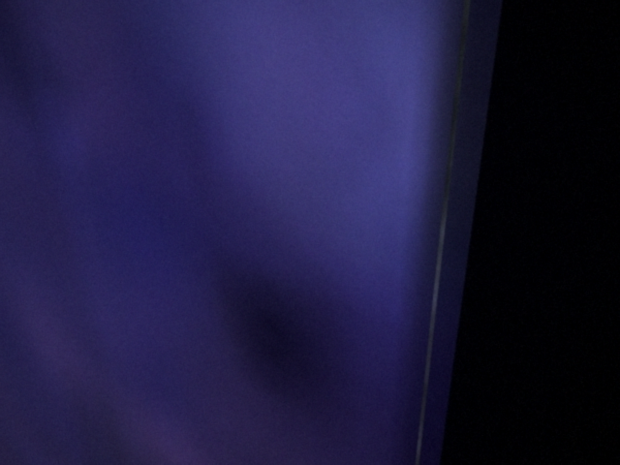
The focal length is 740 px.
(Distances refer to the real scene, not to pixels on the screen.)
> Estimate the distance that separates pixel (x=128, y=404) and pixel (x=461, y=256). Reply in plain English.
Roughly 439 millimetres in a straight line.
> Estimate the distance that separates pixel (x=240, y=9) and pixel (x=406, y=5). Reply in plain English.
Roughly 96 millimetres in a straight line.
> Estimate the distance that separates pixel (x=612, y=423) and pixel (x=47, y=223). Reply in plain English.
Roughly 476 millimetres in a straight line.
